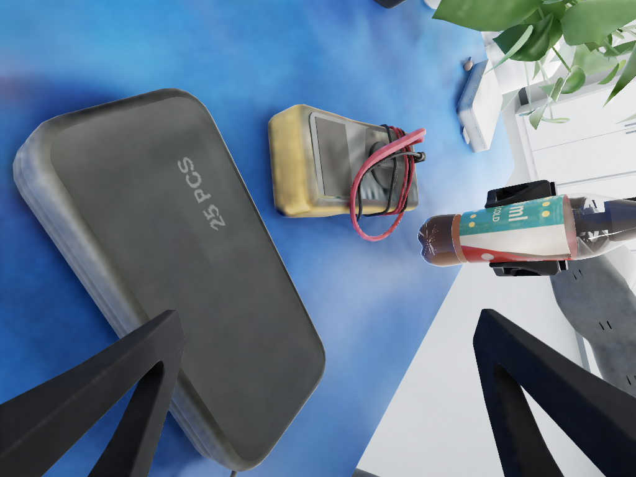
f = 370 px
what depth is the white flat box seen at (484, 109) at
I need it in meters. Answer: approx. 0.65 m
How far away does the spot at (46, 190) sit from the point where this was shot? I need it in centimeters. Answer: approx. 16 cm
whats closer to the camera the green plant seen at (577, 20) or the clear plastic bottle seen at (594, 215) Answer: the clear plastic bottle
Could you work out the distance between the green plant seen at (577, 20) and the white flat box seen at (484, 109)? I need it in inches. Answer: approx. 9 in
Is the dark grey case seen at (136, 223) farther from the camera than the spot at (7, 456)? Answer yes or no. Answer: yes
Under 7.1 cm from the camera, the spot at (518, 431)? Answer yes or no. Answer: no
